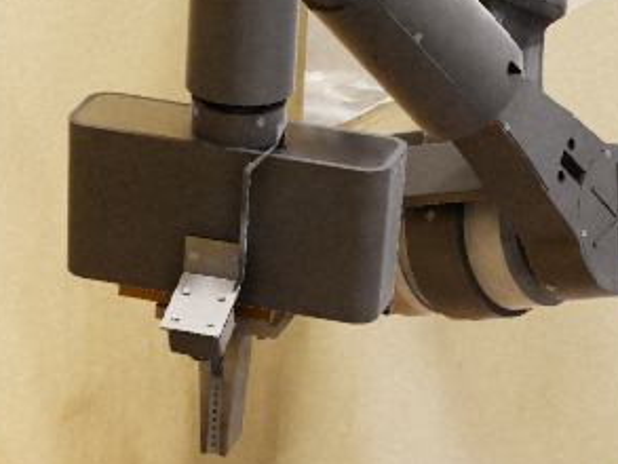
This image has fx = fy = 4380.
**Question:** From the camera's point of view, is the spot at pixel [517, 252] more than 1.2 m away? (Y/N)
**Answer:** Y

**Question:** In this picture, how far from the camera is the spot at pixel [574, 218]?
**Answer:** 2.07 m

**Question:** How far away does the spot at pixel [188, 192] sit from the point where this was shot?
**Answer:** 1.91 m

